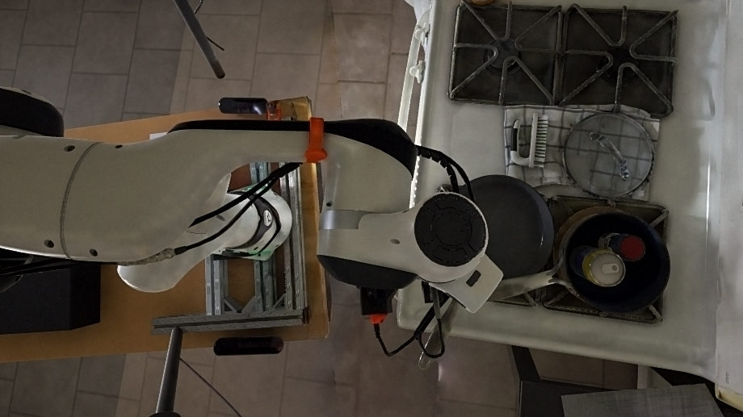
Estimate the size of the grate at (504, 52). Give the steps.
True size ≈ 22.0 cm
Edges: (451, 49), (559, 57)
Size in the image = √((559 - 451)² + (57 - 49)²) = 108 px
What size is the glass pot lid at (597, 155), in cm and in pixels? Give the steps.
True size ≈ 17.0 cm
Edges: (562, 155), (653, 155)
Size in the image = 653 - 562 = 91 px
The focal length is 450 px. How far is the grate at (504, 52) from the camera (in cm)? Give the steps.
Distance from the camera = focal length × true size / size in the image = 450 × 22.0 / 108 = 91.7 cm
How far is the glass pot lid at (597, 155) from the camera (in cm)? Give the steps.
Distance from the camera = focal length × true size / size in the image = 450 × 17.0 / 91 = 84.1 cm
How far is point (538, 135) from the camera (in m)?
0.873
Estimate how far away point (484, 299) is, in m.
0.551
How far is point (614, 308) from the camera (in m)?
0.761
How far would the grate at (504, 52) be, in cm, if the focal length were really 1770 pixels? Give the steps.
Distance from the camera = focal length × true size / size in the image = 1770 × 22.0 / 108 = 360.6 cm
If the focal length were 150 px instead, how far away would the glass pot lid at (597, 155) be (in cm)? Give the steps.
Distance from the camera = focal length × true size / size in the image = 150 × 17.0 / 91 = 28.0 cm
